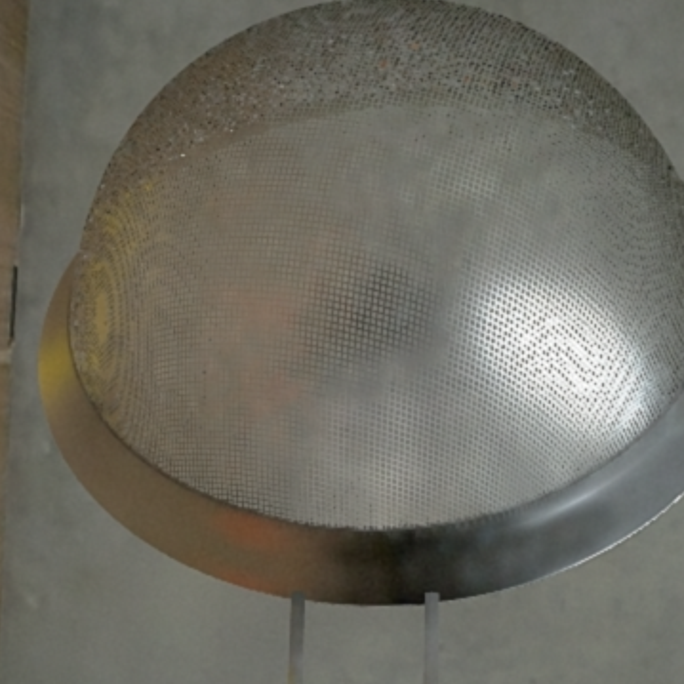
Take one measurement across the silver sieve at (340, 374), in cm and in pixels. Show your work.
Physical size ≈ 10.7 cm
Edges: (165, 554), (618, 91)
Apparent size = √((618 − 165)² + (554 − 91)²) = 648 px
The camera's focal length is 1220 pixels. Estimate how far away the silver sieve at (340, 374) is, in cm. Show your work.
Distance from the camera = focal length × physical size ÷ apparent size = 1220 × 10.7 ÷ 648 = 20.1 cm
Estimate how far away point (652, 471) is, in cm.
19.5
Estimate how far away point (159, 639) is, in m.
0.750
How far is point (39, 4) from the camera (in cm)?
75.7
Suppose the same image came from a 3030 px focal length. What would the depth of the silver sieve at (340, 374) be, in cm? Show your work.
Distance from the camera = focal length × physical size ÷ apparent size = 3030 × 10.7 ÷ 648 = 50.0 cm
